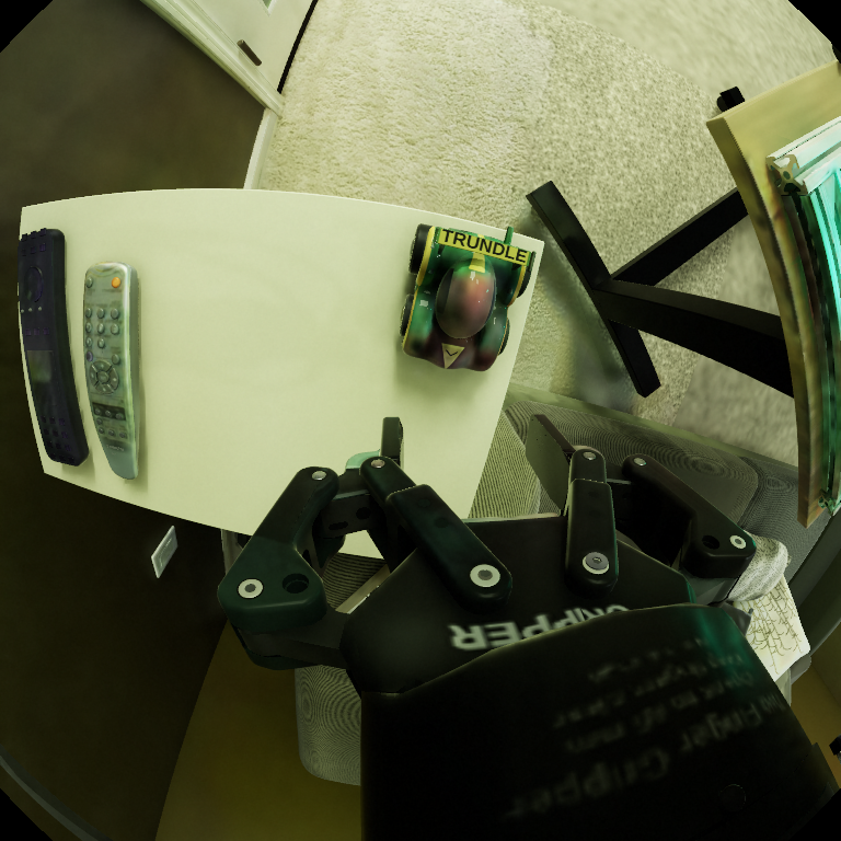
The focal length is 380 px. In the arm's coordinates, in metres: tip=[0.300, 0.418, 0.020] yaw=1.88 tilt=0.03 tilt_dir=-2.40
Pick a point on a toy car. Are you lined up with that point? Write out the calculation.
Toy car: at (451, 271)
Going straight down, the gripper lands at: (445, 379)
Error right in the image ~ -0.004 m
Error up in the image ~ 0.070 m
Image right, in the arm's axes = (cos(yaw), sin(yaw)) = (cos(1.88), sin(1.88)) = (-0.304, 0.953)
Image up, in the arm's axes = (-sin(yaw), cos(yaw)) = (-0.953, -0.304)
Move = error right * image right + error up * image up = -0.004 * (-0.304, 0.953) + 0.070 * (-0.953, -0.304) = (-0.065, -0.025) m
Goal = tip + move = (0.300, 0.418) + (-0.065, -0.025) = (0.235, 0.393) m
Distance to move = sqrt((-0.065)**2 + (-0.025)**2) = 0.070 m
Lined up (within 0.02 m)? 0.070 >= 0.02, so no
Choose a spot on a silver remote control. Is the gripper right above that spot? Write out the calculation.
Silver remote control: at (117, 431)
Going straight down, the gripper lands at: (445, 379)
Error right in the image ~ -0.242 m
Error up in the image ~ -0.027 m
Image right, in the arm's axes = (cos(yaw), sin(yaw)) = (cos(1.88), sin(1.88)) = (-0.304, 0.953)
Image up, in the arm's axes = (-sin(yaw), cos(yaw)) = (-0.953, -0.304)
Move = error right * image right + error up * image up = -0.242 * (-0.304, 0.953) + (-0.027) * (-0.953, -0.304) = (0.099, -0.222) m
Goal = tip + move = (0.300, 0.418) + (0.099, -0.222) = (0.399, 0.196) m
Distance to move = sqrt(0.099**2 + (-0.222)**2) = 0.243 m
Lined up (within 0.02 m)? 0.243 >= 0.02, so no
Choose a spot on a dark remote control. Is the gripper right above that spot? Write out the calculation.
Dark remote control: at (36, 322)
Going straight down, the gripper lands at: (445, 379)
Error right in the image ~ -0.318 m
Error up in the image ~ 0.065 m
Image right, in the arm's axes = (cos(yaw), sin(yaw)) = (cos(1.88), sin(1.88)) = (-0.304, 0.953)
Image up, in the arm's axes = (-sin(yaw), cos(yaw)) = (-0.953, -0.304)
Move = error right * image right + error up * image up = -0.318 * (-0.304, 0.953) + 0.065 * (-0.953, -0.304) = (0.035, -0.323) m
Goal = tip + move = (0.300, 0.418) + (0.035, -0.323) = (0.335, 0.095) m
Distance to move = sqrt(0.035**2 + (-0.323)**2) = 0.325 m
Lined up (within 0.02 m)? 0.325 >= 0.02, so no
